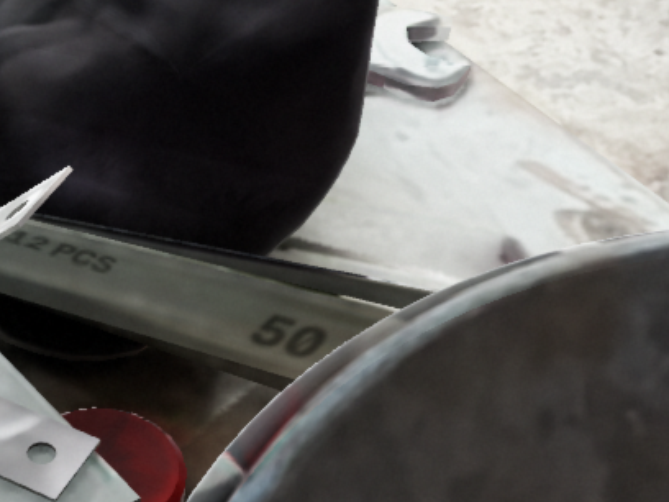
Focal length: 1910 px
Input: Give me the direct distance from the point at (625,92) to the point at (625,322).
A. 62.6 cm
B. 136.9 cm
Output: B.
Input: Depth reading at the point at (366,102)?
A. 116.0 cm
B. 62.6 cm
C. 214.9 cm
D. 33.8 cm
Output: B.
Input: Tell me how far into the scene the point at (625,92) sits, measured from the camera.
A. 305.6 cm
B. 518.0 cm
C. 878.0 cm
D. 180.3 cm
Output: D.
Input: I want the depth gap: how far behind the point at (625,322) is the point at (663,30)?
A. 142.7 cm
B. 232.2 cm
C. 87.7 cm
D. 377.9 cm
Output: A.
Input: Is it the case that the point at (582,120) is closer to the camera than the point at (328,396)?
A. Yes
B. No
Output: B.
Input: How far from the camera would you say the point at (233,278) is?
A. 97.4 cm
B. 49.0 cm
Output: B.
